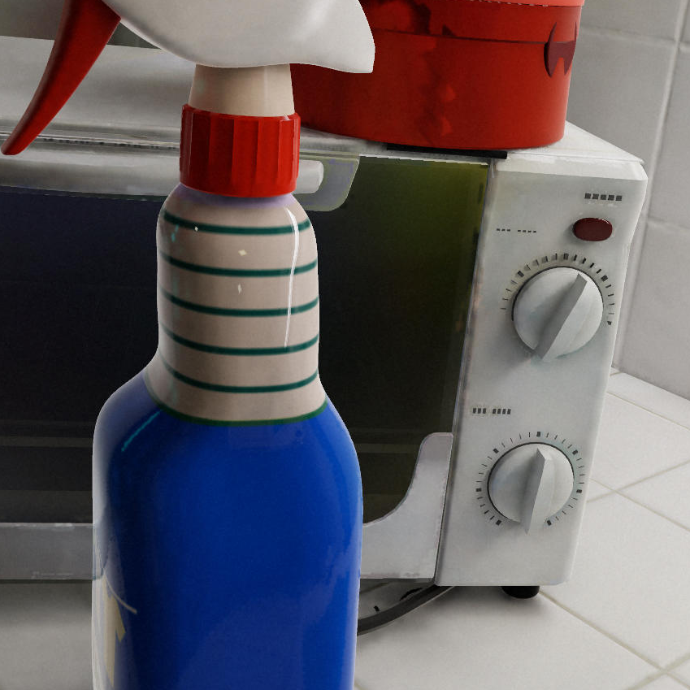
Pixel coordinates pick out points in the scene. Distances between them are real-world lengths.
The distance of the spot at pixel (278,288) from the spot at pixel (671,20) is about 49.6 cm.
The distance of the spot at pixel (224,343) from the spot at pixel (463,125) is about 15.1 cm.
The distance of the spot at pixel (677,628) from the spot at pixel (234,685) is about 25.3 cm.
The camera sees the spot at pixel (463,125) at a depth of 38.8 cm.
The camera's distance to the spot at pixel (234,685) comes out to 29.2 cm.
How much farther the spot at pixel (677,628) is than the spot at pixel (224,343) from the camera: 19.6 cm.
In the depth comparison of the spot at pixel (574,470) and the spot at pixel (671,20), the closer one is the spot at pixel (574,470).
